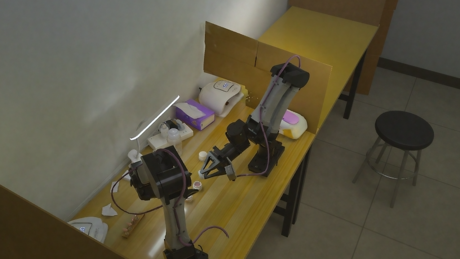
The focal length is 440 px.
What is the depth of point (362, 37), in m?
2.68
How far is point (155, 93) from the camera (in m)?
1.81
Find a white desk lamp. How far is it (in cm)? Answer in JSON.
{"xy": [135, 158], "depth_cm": 172.7}
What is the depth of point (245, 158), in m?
1.83
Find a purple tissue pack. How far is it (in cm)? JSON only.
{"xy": [197, 113], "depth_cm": 194.8}
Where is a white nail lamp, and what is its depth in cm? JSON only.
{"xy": [226, 92], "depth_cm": 202.0}
